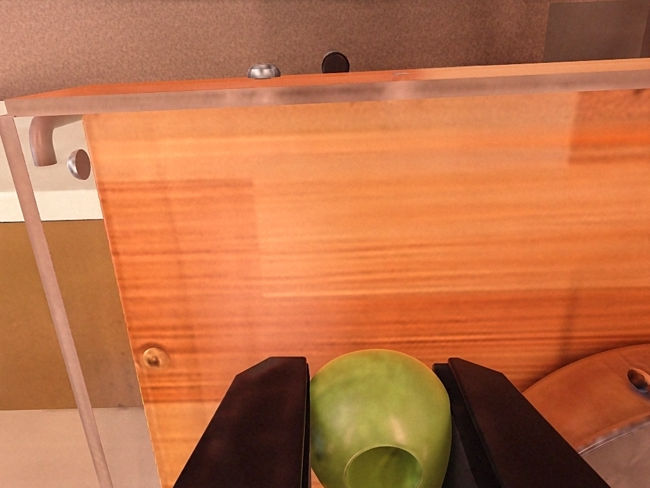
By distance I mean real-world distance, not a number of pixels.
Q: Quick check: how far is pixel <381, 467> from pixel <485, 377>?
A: 21 millimetres.
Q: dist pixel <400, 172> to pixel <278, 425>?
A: 61 millimetres.
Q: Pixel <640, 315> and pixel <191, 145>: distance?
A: 113 millimetres.
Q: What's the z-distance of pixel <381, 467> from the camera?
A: 74 millimetres.
